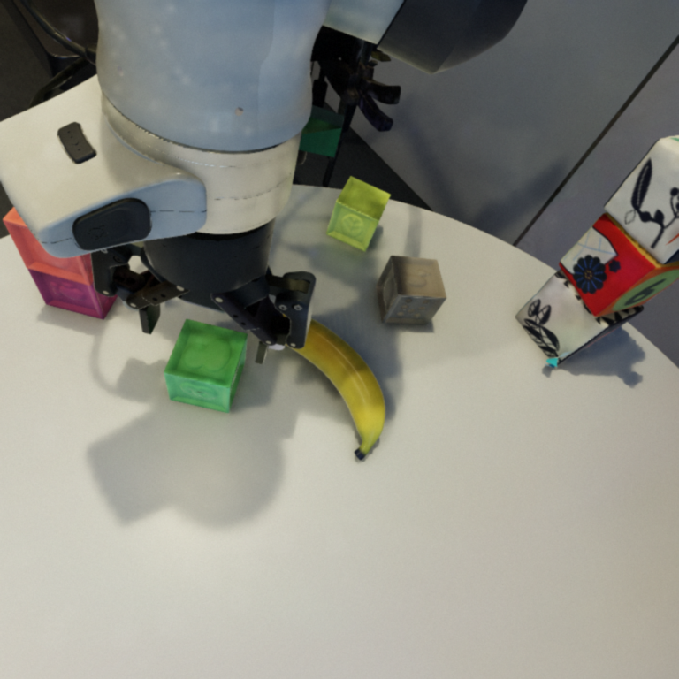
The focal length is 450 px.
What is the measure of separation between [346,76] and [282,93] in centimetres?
57.8

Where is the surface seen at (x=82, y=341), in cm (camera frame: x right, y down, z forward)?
(-23.3, 0.2, 40.7)

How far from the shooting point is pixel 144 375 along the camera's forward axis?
40.5cm

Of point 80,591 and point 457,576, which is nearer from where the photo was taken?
point 80,591

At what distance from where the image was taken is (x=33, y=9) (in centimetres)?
26.0

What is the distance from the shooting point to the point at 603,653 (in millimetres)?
373

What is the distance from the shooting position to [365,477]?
403mm

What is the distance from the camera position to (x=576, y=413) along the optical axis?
0.500 meters

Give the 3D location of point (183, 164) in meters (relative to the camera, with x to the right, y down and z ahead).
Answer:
(-0.061, -0.069, 0.176)

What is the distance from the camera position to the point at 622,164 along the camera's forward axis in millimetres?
1217

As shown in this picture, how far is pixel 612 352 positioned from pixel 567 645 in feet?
1.127

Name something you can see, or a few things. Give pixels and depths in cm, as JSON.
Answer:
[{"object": "yellow-green block", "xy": [347, 213], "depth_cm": 52.2}, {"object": "yellow banana", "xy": [366, 403], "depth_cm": 40.5}, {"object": "grey block", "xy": [416, 303], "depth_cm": 48.0}, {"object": "soft cube", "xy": [610, 255], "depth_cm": 44.1}, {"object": "green block", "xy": [198, 356], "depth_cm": 37.0}]

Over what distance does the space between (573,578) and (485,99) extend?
4.783ft

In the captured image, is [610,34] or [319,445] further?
[610,34]

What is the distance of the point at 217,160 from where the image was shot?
17.6cm

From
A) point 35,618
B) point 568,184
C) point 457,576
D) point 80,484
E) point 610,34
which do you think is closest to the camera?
point 35,618

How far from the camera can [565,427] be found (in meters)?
0.486

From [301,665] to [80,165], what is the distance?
1.120 feet
